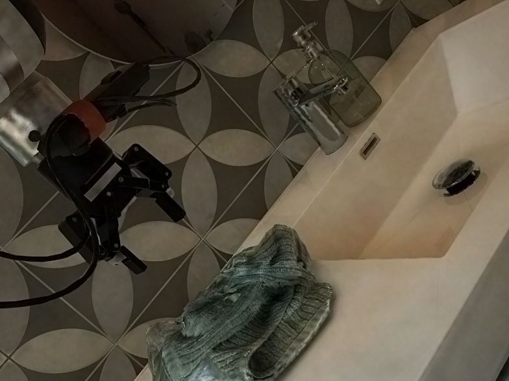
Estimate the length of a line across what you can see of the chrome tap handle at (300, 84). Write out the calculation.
Physical span ≈ 4.3 cm
Edge pixels: (289, 73), (307, 91)
Span in pixels = √((307 - 289)² + (91 - 73)²) = 25 px
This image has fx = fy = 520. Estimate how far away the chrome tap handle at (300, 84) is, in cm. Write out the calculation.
Depth = focal length × physical span / span in pixels = 520 × 4.3 / 25 = 89.4 cm
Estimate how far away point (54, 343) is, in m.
0.781
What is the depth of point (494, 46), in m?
0.861
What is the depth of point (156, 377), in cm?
66.5
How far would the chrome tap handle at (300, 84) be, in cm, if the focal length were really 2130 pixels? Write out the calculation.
Depth = focal length × physical span / span in pixels = 2130 × 4.3 / 25 = 366.4 cm
